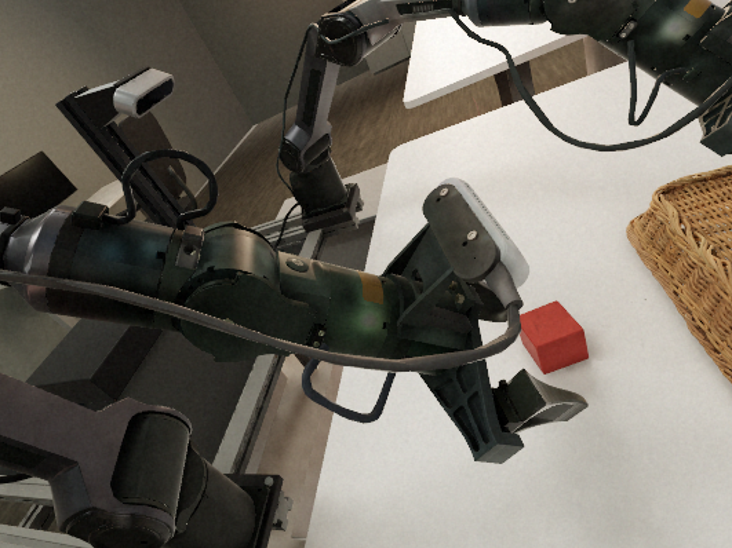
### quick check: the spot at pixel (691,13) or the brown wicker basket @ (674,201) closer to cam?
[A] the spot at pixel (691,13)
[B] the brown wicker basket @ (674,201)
A

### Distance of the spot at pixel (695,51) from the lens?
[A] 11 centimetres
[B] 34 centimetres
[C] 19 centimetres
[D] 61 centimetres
B

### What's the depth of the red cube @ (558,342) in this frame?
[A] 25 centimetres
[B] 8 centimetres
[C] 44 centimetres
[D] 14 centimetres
C

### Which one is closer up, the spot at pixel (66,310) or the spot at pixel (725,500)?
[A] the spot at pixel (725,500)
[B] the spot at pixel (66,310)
B

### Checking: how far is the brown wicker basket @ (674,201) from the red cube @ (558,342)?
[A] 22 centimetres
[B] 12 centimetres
A

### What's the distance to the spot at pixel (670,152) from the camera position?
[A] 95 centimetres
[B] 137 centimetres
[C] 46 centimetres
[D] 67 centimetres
D

